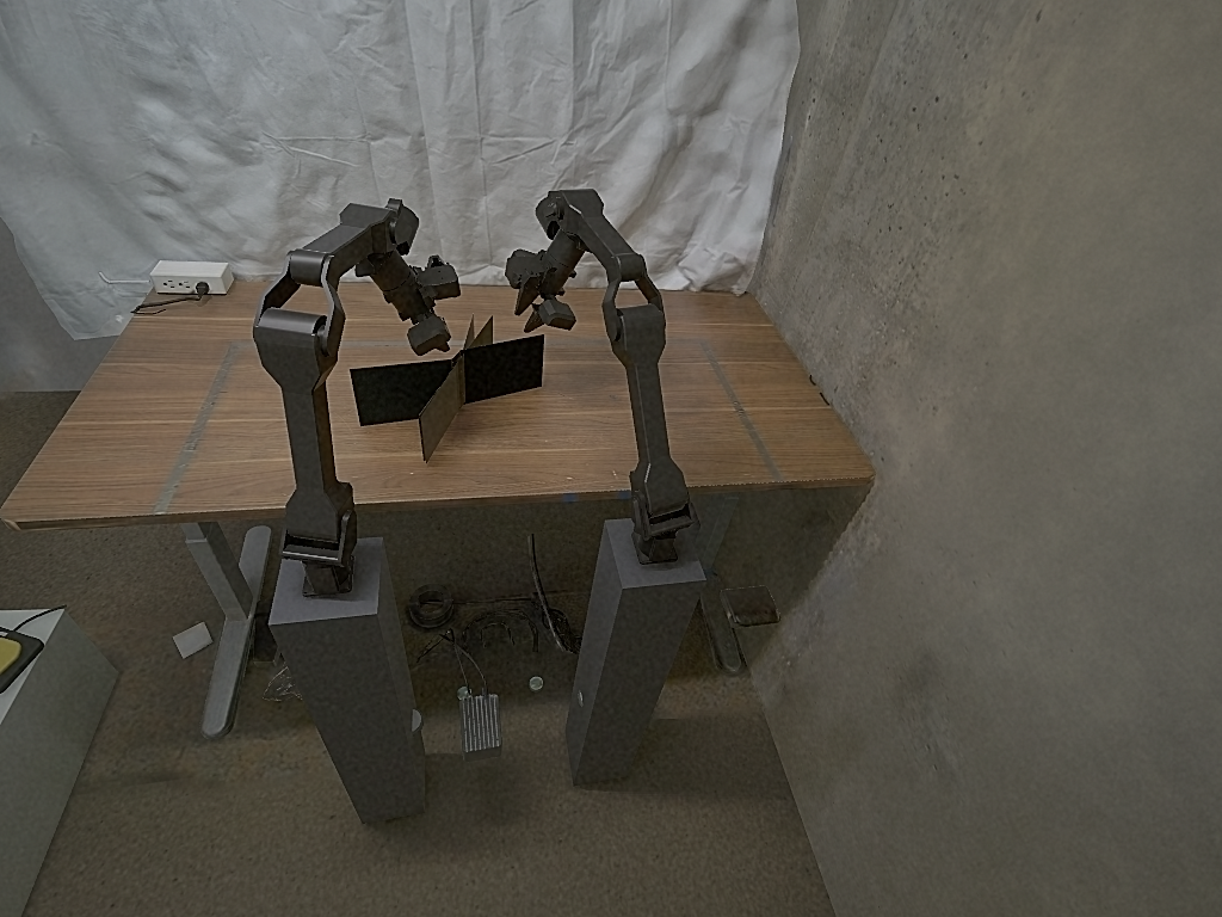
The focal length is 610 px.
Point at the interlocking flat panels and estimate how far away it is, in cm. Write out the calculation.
Position in the image: (514, 367)
Opposite edges: (366, 426), (544, 345)
Apparent span = √((544 - 366)² + (426 - 345)²) = 196 px
Actual span ≈ 37.2 cm
Depth = focal length × actual span / apparent span = 610 × 37.2 / 196 = 115.8 cm
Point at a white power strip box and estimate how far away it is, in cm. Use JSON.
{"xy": [211, 275], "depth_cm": 134.4}
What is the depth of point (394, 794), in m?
1.334
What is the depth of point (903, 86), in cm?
112.7
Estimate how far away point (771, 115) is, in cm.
139.0
